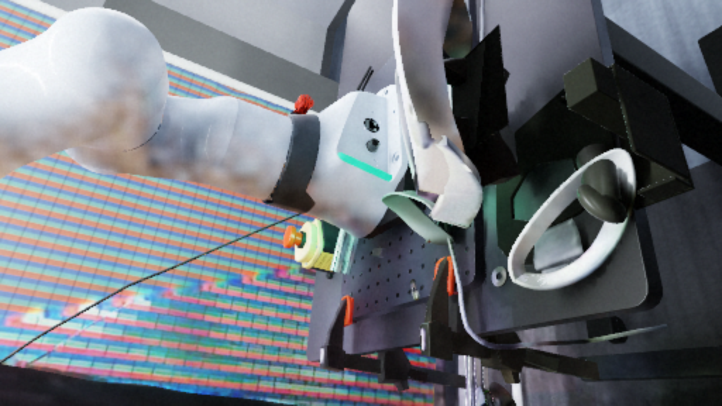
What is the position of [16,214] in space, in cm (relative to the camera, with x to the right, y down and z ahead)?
(-82.9, 2.9, 107.8)

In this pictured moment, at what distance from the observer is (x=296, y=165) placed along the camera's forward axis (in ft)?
1.73

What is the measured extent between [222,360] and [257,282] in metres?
0.23

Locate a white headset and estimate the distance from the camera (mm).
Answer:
(440, 148), 288 mm

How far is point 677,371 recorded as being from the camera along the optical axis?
94.0cm

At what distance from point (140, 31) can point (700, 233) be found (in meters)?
1.23

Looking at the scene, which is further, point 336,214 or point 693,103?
point 693,103

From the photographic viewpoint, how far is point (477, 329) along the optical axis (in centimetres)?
43.8

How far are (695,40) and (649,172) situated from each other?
1.20 m

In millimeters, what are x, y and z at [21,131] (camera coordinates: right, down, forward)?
(-302, -63, 399)

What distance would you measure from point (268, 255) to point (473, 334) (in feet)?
3.28

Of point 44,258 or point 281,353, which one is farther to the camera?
point 281,353

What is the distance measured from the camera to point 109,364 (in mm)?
1057

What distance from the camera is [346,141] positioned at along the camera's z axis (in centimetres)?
55.5

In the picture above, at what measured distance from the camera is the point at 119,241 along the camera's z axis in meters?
1.17

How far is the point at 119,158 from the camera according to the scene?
0.50 meters

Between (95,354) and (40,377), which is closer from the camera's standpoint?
(40,377)

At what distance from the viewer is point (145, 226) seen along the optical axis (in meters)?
1.21
